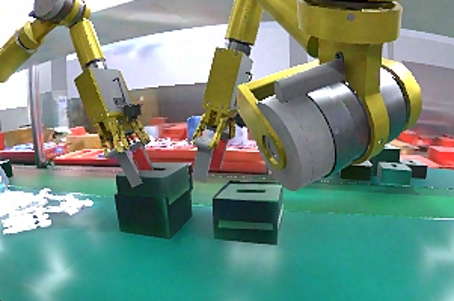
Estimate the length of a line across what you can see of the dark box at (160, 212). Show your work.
Real span ≈ 14.3 cm
Edges: (117, 220), (191, 207)
Apparent span = √((191 - 117)² + (220 - 207)²) = 75 px
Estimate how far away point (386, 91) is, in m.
0.190
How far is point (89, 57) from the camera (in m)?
0.413
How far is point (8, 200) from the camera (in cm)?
61.4
